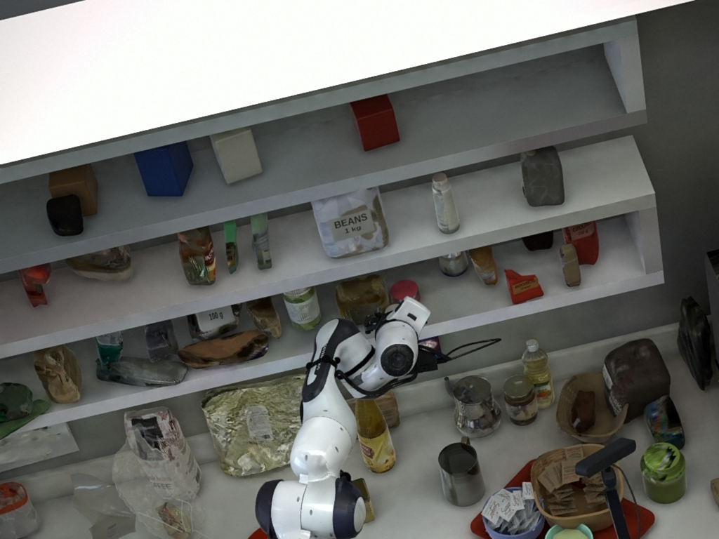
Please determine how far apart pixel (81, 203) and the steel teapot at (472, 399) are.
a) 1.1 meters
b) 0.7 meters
a
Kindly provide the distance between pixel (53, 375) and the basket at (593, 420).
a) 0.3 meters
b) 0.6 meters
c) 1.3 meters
c
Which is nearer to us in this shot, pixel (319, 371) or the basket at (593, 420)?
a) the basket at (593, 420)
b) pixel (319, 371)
b
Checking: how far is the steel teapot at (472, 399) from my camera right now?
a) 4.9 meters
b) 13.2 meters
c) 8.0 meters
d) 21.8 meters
a
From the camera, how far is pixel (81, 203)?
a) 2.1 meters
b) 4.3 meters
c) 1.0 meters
b
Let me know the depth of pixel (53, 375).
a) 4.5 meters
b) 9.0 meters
a
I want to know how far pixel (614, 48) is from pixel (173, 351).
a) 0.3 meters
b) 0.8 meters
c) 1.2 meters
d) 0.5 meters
c
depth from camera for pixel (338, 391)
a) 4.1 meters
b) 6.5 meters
a
